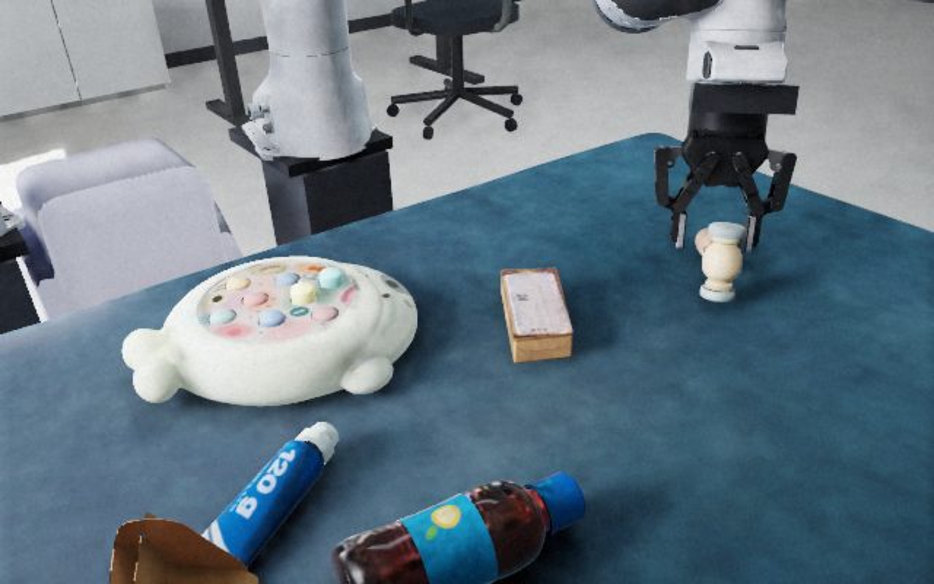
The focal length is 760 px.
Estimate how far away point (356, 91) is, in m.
1.082
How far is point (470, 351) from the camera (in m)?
0.684
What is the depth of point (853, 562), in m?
0.478
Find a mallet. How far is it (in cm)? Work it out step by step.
Location: (721, 269)
Edge pixels: (714, 301), (721, 222)
Size in pixels = √((721 - 714)² + (301 - 222)²) = 79 px
Real size ≈ 7.6 cm
Distance = focal length × real size / size in pixels = 760 × 7.6 / 79 = 73.1 cm
